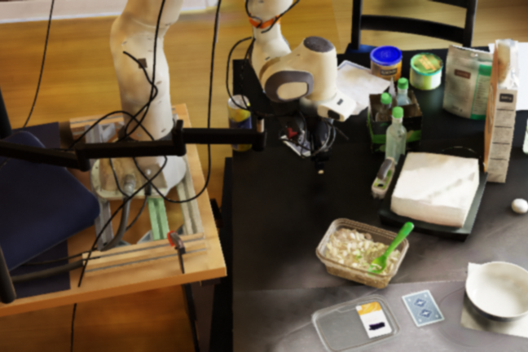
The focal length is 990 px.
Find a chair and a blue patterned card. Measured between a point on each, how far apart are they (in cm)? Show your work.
Chair: at (429, 27), depth ≈ 318.8 cm
Blue patterned card: at (424, 305), depth ≈ 212.6 cm
Gap in the image plane ≈ 78.3 cm
Depth gap = 318.8 - 212.6 = 106.2 cm
Distance = √(gap in the image plane² + depth gap²) = √(78.3² + 106.2²) = 131.9 cm
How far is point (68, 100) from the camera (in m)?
3.94
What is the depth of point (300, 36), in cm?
418.7
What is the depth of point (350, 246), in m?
2.20
